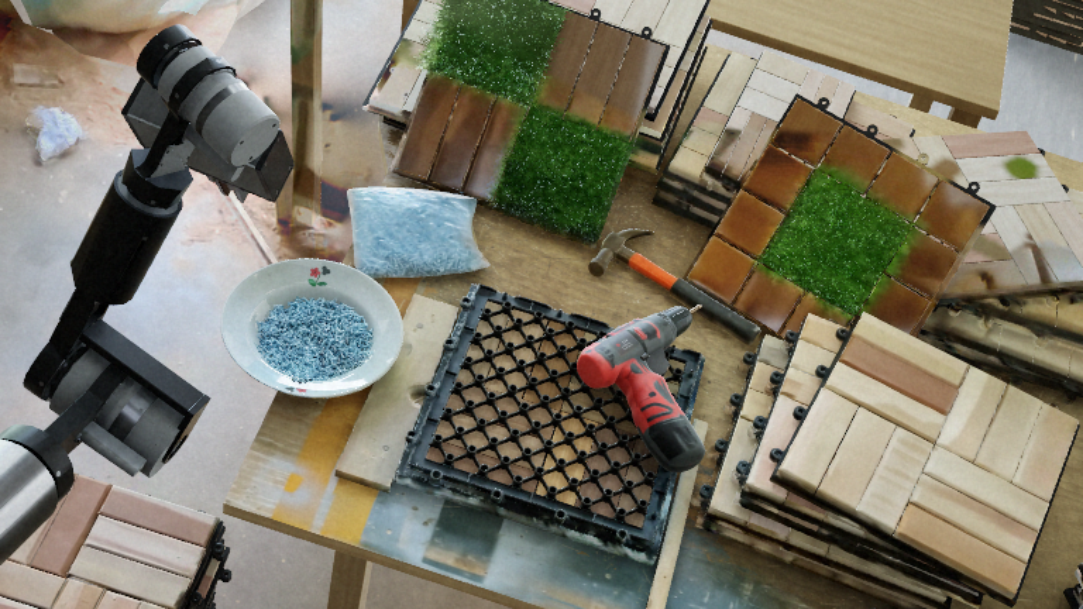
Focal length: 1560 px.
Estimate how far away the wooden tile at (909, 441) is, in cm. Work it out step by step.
Physical size ≈ 29.2 cm
Edges: (815, 392), (1047, 514)
Size in pixels = sqrt((1047 - 815)^2 + (514 - 392)^2) = 262 px
Depth = focal length * physical size / size in pixels = 1560 * 29.2 / 262 = 173.9 cm
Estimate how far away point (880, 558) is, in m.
1.753
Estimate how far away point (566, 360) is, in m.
1.905
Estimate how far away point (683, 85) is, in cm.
219.8
